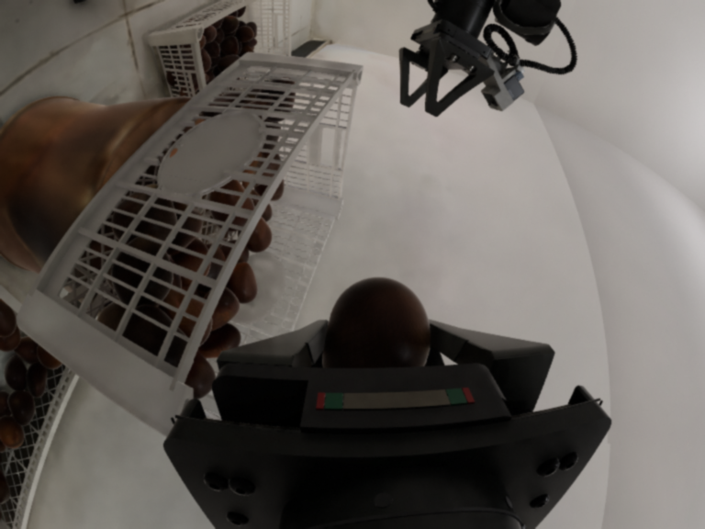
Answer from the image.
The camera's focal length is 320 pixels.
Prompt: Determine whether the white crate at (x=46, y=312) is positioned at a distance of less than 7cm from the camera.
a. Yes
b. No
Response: b. No

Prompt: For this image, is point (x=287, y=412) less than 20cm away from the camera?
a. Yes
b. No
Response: a. Yes

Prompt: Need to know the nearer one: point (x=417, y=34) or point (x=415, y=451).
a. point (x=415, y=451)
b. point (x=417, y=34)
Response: a. point (x=415, y=451)

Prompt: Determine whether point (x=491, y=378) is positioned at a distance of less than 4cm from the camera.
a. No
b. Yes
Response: a. No

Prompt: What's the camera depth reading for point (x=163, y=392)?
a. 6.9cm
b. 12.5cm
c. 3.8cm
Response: b. 12.5cm

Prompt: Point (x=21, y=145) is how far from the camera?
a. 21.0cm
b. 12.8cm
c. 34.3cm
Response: a. 21.0cm

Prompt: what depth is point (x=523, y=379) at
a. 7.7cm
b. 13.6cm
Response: a. 7.7cm

